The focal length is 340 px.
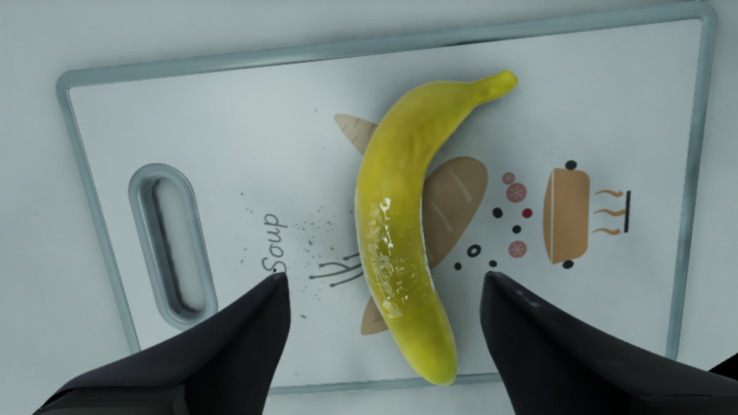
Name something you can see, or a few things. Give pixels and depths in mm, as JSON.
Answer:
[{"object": "yellow banana", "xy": [390, 217], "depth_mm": 168}]

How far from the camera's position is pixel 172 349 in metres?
0.070

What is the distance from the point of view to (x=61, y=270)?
0.232 metres

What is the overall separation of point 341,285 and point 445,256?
68mm

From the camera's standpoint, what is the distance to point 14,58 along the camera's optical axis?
0.202 meters

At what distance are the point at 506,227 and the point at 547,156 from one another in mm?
47

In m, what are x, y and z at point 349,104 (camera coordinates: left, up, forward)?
(0.011, 0.059, 0.193)

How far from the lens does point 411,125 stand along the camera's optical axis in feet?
0.532

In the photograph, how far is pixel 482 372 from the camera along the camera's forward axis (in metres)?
0.229

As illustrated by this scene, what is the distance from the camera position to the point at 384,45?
0.606 ft

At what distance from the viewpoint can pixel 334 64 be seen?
188 millimetres

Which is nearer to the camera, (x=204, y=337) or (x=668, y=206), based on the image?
(x=204, y=337)

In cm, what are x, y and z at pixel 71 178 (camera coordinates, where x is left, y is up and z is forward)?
(19.1, 1.9, 21.7)

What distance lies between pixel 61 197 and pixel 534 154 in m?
0.299

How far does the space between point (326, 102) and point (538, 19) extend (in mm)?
123

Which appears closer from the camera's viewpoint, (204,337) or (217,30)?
(204,337)

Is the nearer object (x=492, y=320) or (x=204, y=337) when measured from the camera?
(x=204, y=337)

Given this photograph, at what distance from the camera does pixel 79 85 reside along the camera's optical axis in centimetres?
19.3
